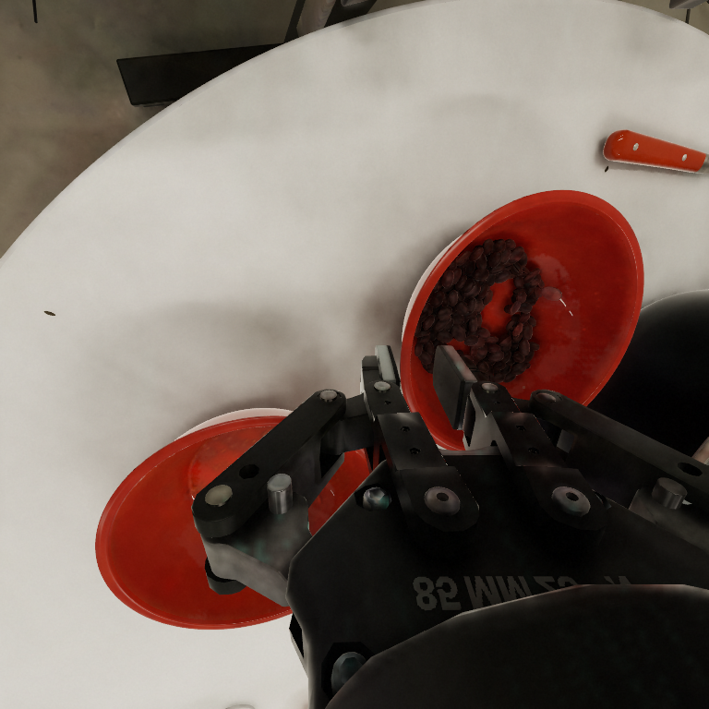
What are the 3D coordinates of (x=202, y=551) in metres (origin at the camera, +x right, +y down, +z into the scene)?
(-0.105, 0.136, 0.254)

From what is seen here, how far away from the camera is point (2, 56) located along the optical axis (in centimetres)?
64.4

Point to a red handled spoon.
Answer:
(658,151)

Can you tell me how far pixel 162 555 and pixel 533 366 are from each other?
0.284 meters

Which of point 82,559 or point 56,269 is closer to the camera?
point 56,269

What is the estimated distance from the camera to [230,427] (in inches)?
7.05

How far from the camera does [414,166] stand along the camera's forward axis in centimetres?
21.0

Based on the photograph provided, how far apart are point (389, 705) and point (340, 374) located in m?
0.215

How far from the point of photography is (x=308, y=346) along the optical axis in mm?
236

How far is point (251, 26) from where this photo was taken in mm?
724

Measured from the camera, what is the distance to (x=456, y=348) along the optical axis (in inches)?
10.43

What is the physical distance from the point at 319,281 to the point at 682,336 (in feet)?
0.839

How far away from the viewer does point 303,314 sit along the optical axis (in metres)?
0.226

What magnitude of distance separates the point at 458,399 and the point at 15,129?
97.1 cm

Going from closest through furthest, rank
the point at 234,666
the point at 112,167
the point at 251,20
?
the point at 112,167 < the point at 234,666 < the point at 251,20

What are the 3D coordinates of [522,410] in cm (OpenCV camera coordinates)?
(5.7, 1.9, 12.4)

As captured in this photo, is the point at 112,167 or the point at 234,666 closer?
the point at 112,167

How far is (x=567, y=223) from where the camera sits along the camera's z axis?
0.696 feet
